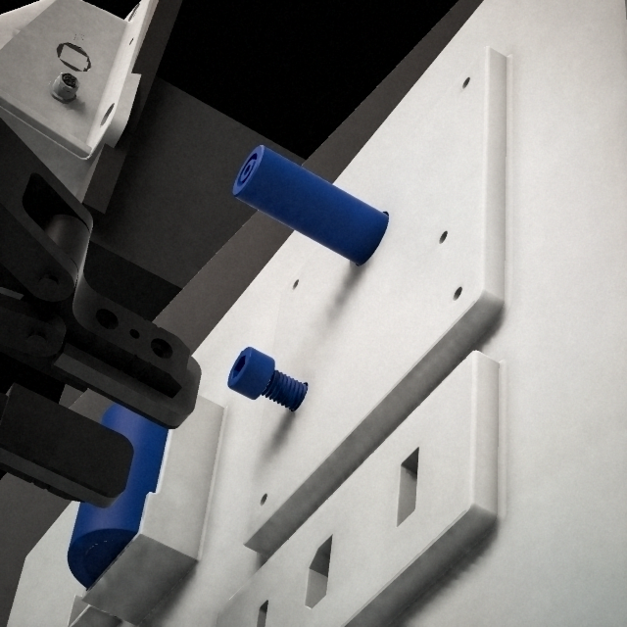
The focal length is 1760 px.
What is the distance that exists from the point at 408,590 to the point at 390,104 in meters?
0.256

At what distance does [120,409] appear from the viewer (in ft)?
1.844

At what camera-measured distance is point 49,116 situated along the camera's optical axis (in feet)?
3.389

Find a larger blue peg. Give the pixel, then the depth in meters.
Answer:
[268, 172], 0.480 meters

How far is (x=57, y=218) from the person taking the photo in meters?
0.427

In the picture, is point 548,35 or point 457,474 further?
point 548,35

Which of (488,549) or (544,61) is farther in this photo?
(544,61)

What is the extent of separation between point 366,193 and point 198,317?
0.604 feet

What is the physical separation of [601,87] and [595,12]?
0.115 feet

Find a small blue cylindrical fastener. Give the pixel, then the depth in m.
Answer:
(254, 380), 0.479 m

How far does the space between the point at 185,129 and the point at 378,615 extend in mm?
726

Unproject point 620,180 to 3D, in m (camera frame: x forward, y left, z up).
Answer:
(0.389, -0.068, 0.029)

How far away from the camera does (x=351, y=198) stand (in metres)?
0.491

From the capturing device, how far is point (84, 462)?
0.469m

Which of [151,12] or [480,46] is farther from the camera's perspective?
[151,12]

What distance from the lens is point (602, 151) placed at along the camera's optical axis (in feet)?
1.331

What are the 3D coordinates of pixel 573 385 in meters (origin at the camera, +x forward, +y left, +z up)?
(0.363, -0.054, -0.015)

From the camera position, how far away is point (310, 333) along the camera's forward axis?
50.7 centimetres

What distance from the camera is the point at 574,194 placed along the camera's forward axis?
1.338 feet
